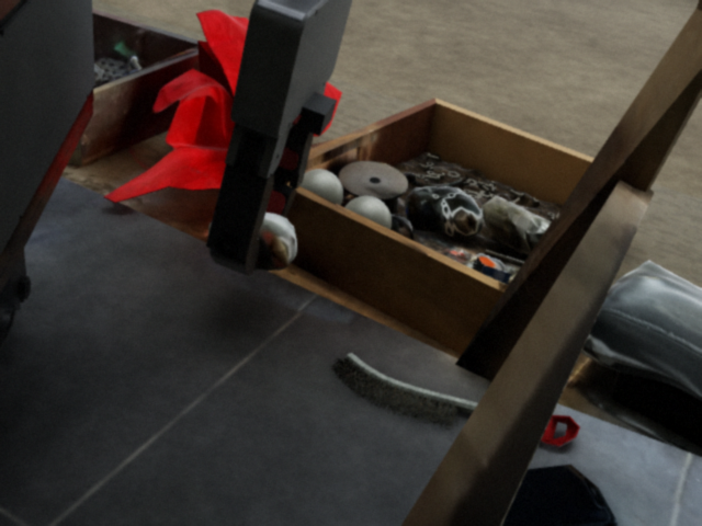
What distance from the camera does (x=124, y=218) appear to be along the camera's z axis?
1027 millimetres

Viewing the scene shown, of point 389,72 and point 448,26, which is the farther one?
point 448,26

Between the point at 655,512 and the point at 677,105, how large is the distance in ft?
1.172

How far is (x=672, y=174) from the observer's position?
1.431m

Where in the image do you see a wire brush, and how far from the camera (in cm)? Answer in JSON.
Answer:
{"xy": [359, 370], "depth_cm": 81.5}

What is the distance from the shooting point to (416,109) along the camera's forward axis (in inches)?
49.50

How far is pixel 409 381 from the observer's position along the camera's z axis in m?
0.832

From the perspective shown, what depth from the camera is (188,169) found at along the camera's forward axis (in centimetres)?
106.6

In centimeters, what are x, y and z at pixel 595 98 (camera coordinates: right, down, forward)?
(51.6, -34.9, 172.7)

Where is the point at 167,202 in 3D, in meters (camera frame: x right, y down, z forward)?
(-0.251, -0.083, 1.117)

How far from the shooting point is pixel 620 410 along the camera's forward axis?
0.869 metres

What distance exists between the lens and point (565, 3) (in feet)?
7.939

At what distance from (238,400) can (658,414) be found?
1.434 feet

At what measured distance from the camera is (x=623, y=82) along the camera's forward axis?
184.3 cm

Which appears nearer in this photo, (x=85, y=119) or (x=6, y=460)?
(x=6, y=460)

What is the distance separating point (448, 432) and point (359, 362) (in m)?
0.116

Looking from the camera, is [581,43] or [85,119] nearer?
[85,119]

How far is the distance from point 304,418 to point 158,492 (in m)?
0.156
